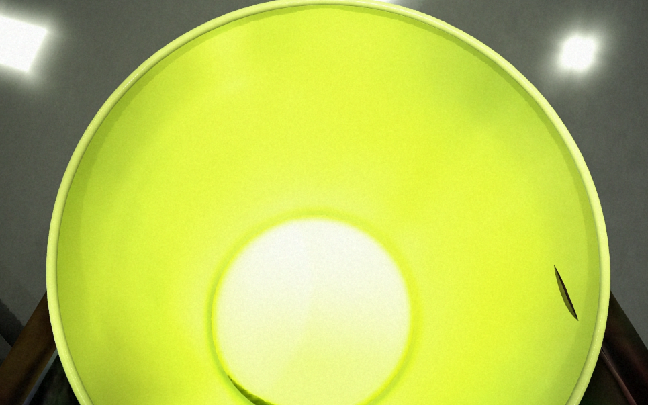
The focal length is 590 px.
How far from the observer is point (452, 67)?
0.098 m

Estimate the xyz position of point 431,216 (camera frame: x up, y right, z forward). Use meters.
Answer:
(-0.003, 0.025, 0.137)

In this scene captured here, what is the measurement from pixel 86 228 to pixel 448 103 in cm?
6.5

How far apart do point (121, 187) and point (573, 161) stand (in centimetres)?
7.1

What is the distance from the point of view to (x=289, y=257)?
0.162 meters

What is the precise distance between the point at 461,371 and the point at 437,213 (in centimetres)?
3.5

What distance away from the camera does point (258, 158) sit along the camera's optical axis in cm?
13.1

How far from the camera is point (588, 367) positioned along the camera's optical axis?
0.249 ft

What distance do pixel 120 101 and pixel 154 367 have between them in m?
0.048

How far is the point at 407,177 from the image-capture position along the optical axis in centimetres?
13.4

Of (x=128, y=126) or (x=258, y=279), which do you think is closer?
(x=128, y=126)

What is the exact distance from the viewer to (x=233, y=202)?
0.464ft

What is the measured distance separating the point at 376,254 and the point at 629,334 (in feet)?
0.284

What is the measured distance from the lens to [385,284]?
161 mm

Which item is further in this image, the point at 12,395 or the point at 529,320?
the point at 529,320

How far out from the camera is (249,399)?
0.491ft

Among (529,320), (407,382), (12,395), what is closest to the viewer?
(12,395)

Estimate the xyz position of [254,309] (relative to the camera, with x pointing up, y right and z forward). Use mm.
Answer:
(-29, -19, 157)

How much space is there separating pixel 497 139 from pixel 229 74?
0.048 m

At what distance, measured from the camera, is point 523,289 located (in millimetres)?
103

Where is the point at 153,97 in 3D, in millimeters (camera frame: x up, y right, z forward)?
(17, -27, 93)

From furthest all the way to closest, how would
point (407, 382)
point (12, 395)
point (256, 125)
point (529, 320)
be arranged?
point (407, 382), point (256, 125), point (529, 320), point (12, 395)

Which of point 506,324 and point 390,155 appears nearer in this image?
point 506,324
